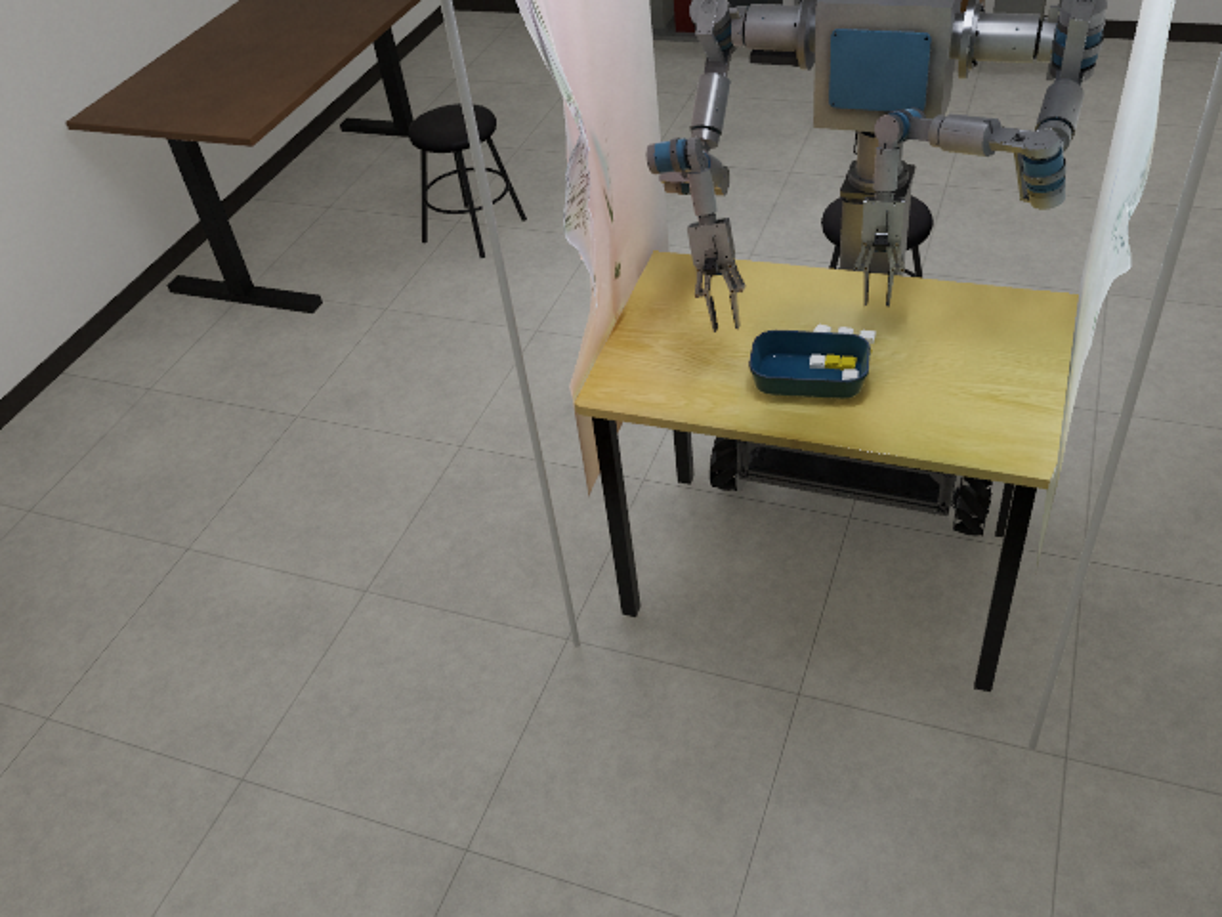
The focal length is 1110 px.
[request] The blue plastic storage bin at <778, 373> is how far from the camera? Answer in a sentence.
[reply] The z-distance from the camera to the blue plastic storage bin at <778, 373> is 2.37 m.
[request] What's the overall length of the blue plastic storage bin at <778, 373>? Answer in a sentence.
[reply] The actual length of the blue plastic storage bin at <778, 373> is close to 0.25 m.
